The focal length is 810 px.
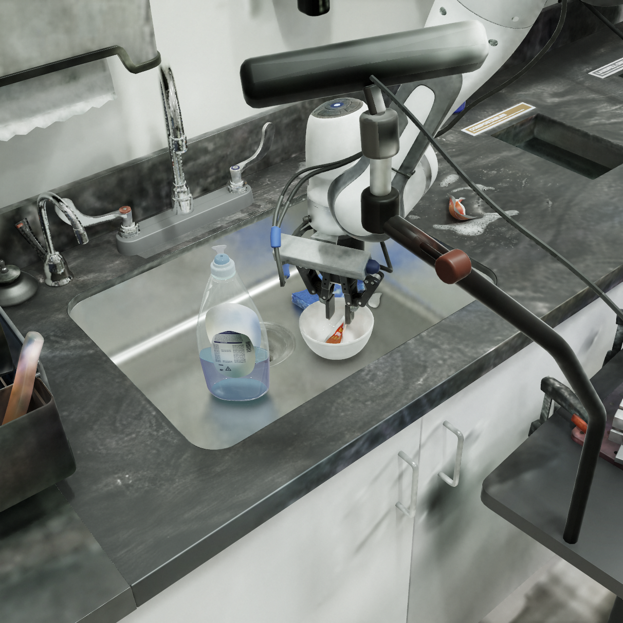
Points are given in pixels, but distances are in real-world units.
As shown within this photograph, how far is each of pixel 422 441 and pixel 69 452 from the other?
0.464m

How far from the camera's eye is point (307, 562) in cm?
103.6

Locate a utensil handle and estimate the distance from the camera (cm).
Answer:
[34,341], 80.8 cm

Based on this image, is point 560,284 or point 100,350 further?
point 560,284

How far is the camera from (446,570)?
135.6 cm

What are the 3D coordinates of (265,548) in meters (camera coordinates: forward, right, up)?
(0.954, -0.054, -0.277)

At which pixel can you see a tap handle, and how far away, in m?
(266, 140), 1.384 m

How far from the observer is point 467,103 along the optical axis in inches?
65.61

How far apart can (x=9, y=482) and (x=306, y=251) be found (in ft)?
1.627

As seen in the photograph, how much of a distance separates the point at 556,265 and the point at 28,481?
79.6 centimetres

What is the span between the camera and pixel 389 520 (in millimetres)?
1129

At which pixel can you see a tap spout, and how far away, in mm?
(166, 86), 1080 mm

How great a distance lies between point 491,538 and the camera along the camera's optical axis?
1421 millimetres

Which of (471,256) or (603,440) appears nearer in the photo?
(603,440)

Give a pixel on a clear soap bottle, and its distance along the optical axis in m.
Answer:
(236, 319), 1.128 m

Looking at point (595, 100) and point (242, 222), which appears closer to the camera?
point (242, 222)

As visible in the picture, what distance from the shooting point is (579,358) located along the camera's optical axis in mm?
1294

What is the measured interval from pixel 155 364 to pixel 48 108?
1.465ft

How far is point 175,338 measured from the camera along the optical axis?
133.6cm

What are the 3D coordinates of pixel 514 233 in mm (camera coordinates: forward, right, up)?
(1286, 321, 123)

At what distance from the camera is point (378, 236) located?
1.009 metres
